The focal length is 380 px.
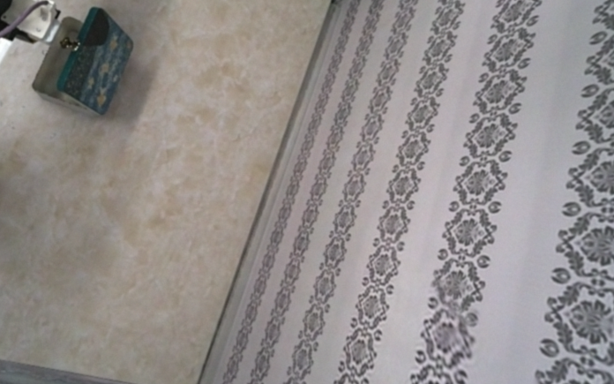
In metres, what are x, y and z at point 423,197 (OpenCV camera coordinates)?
(0.156, 0.005, 0.522)

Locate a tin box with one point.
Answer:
(102, 63)

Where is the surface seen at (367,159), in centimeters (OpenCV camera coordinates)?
(10.7, -6.1, 68.1)

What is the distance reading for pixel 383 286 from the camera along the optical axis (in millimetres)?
532

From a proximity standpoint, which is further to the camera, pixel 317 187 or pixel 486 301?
pixel 317 187

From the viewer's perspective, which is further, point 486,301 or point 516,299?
point 486,301

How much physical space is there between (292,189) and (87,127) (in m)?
0.482

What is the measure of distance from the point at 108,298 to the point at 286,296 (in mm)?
387

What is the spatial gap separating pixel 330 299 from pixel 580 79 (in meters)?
0.444

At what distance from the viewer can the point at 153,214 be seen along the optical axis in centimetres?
84.7

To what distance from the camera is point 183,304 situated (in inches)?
34.50

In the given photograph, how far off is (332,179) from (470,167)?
0.336m

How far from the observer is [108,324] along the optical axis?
2.647 ft

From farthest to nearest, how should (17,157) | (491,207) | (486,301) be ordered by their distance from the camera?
(17,157)
(491,207)
(486,301)

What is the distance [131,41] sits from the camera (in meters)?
0.751

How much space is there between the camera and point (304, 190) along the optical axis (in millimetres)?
864

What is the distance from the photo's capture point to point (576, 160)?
36.0 centimetres

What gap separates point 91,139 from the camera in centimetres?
79.0
